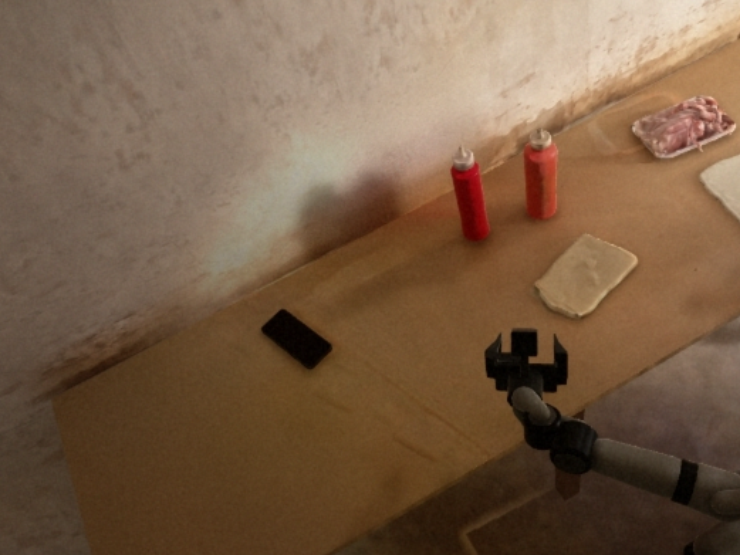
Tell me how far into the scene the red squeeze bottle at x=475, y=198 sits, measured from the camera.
1.58 metres
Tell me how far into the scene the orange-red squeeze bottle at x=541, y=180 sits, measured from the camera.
1.59 metres
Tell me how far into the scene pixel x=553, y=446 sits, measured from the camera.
1.12 metres
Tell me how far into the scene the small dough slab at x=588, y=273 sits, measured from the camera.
1.57 metres
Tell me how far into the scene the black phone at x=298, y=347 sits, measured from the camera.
1.61 metres
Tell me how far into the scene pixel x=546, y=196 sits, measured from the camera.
1.63 metres
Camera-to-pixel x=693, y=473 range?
1.05 metres
